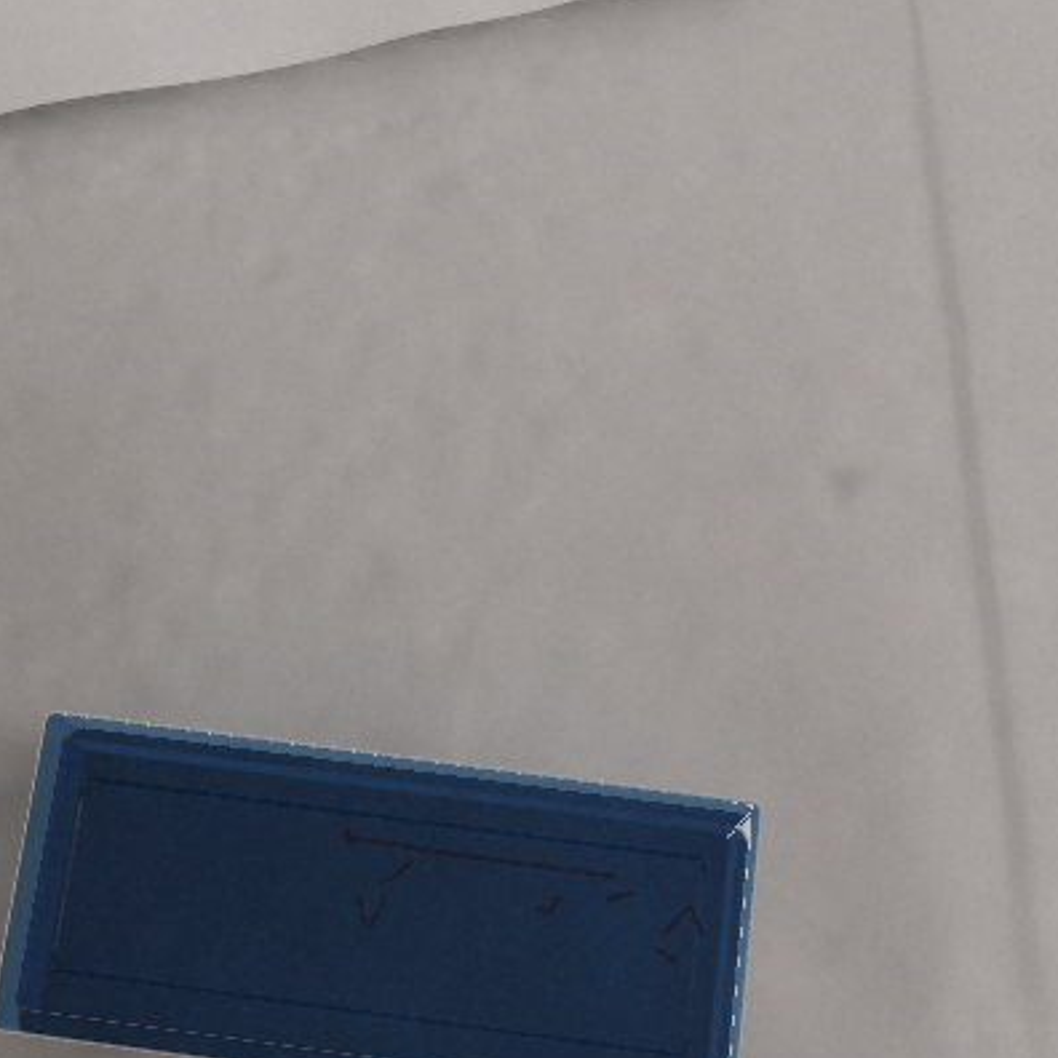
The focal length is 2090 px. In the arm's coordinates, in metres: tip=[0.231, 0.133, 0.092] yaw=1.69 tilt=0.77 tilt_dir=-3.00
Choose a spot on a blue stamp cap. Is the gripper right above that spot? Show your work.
Blue stamp cap: at (607, 955)
Where the gripper would land: (451, 899)
Gap right in the picture ≈ 0.010 m
Gap up in the picture ≈ -0.004 m
Picture right, in the arm's axes = (cos(yaw), sin(yaw)) = (cos(1.69), sin(1.69)) = (-0.119, 0.993)
Picture up, in the arm's axes = (-sin(yaw), cos(yaw)) = (-0.993, -0.119)
Move = gap right × picture right + gap up × picture up = 0.010 × (-0.119, 0.993) + (-0.004) × (-0.993, -0.119) = (0.003, 0.010) m
New position = tip + move = (0.231, 0.133) + (0.003, 0.010) = (0.234, 0.143) m
Distance to move = √(0.003² + 0.010²) = 0.010 m
Lined up (within 0.02 m)? 0.010 < 0.02, so yes
